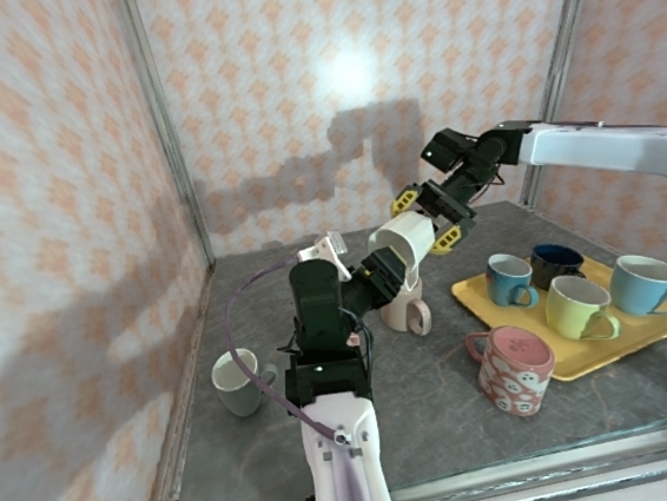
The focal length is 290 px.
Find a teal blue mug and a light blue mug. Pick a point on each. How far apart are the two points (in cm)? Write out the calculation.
Teal blue mug: at (503, 284), depth ≈ 63.0 cm
Light blue mug: at (651, 284), depth ≈ 55.4 cm
Gap in the image plane ≈ 22.7 cm
Depth gap = 63.0 − 55.4 = 7.6 cm
Distance = √(gap in the image plane² + depth gap²) = √(22.7² + 7.6²) = 23.9 cm
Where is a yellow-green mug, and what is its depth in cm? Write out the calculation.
Pixel: (590, 301)
Edges: (583, 278), (583, 339)
Apparent size = 339 − 278 = 61 px
Physical size ≈ 11.6 cm
Depth = focal length × physical size / apparent size = 290 × 11.6 / 61 = 55.1 cm
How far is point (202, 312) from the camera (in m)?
0.882
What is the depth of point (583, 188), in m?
0.906
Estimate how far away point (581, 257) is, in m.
0.654
